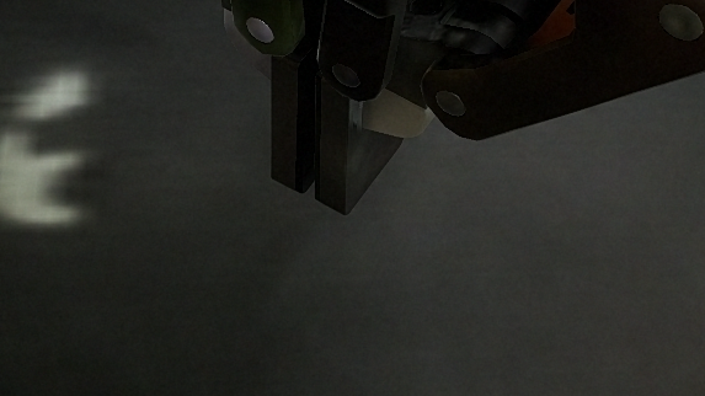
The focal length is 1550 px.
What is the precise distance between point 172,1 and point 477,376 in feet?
0.36

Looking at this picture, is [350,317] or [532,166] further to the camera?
[532,166]

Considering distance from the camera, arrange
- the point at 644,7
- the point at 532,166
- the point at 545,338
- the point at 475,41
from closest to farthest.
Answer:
the point at 644,7 → the point at 475,41 → the point at 545,338 → the point at 532,166

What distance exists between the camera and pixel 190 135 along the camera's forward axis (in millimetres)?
317

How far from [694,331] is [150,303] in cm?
10.3

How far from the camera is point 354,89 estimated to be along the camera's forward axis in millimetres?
244

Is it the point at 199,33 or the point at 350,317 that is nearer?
the point at 350,317

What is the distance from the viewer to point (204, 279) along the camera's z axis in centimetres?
29.8

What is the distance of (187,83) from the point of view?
325 mm

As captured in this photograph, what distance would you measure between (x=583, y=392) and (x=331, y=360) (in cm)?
4.7

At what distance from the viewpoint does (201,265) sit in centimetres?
29.9

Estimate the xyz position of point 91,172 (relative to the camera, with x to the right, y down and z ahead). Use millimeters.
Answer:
(-52, -5, 311)

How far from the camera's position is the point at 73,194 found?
30.8 cm

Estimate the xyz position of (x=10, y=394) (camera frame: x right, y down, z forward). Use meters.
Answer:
(-0.062, 0.036, 0.282)

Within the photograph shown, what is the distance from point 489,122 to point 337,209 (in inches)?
2.16

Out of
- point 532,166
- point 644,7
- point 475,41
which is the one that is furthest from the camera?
point 532,166

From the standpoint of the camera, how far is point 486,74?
0.730 ft

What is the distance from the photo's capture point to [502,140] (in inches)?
12.58

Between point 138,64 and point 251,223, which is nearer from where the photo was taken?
point 251,223

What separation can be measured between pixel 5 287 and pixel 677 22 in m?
0.15

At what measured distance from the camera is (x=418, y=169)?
31.5cm

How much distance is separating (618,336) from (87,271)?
102 mm

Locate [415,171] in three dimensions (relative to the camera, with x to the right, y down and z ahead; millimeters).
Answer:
(13, -5, 314)
